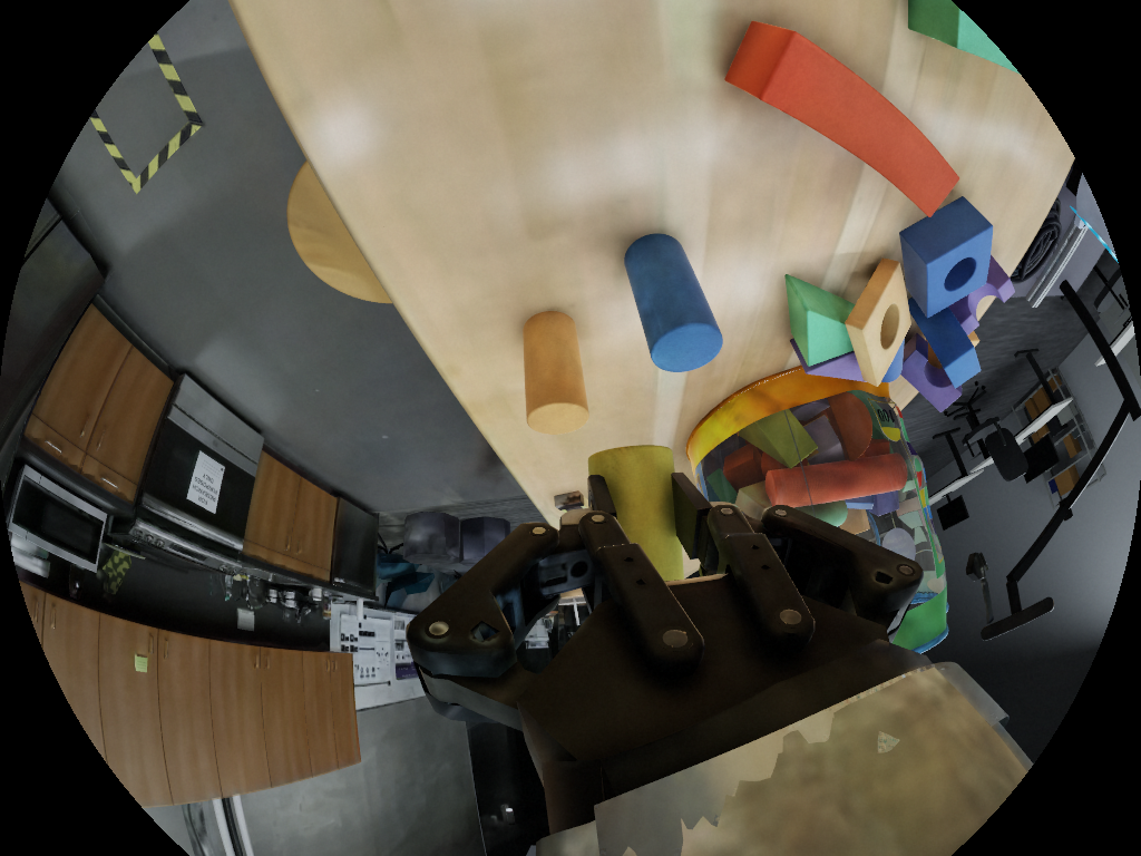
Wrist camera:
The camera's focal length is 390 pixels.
Ignore everything else; how wide is the orange cylinder seen at (x=561, y=348)? [cm] Format: JSON -> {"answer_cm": 3.6}
Length of the orange cylinder seen at (x=561, y=348) (longest side)? [cm] Format: JSON -> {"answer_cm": 8.3}
Say which is more distant from the camera: the tan block seen at (x=873, y=350) or the blue cylinder block seen at (x=659, y=259). Format: JSON -> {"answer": "tan block"}
